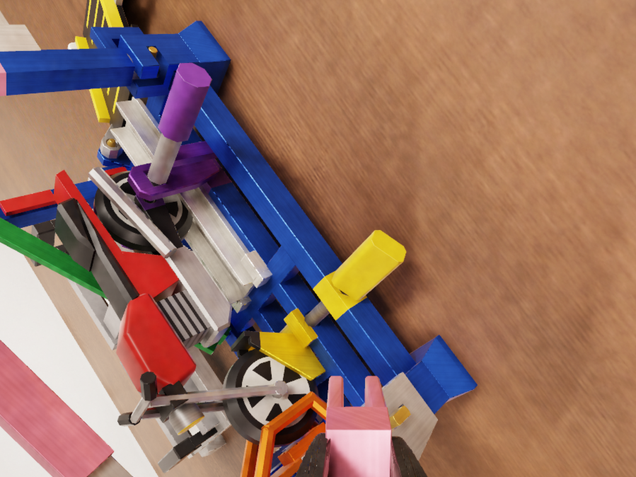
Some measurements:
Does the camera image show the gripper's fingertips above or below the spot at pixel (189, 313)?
below
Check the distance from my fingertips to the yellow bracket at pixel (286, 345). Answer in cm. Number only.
12.8
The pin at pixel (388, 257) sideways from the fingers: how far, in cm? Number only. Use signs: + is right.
1.4
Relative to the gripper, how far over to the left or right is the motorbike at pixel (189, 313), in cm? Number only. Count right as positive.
-7.5
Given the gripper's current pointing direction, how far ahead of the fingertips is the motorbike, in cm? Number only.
10.3
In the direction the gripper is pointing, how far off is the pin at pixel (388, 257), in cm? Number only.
8.9
